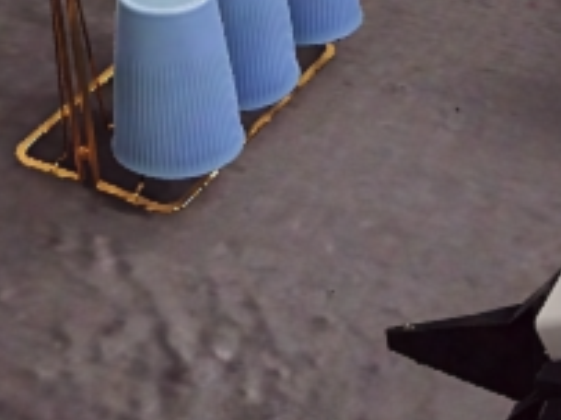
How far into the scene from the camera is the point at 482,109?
3.189 feet

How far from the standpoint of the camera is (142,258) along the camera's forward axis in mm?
843

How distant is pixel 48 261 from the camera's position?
0.840 metres

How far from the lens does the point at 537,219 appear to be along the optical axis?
2.881 feet

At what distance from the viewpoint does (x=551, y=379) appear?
506 millimetres

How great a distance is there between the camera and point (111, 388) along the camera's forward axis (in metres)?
0.759

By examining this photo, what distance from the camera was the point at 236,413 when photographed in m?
0.746
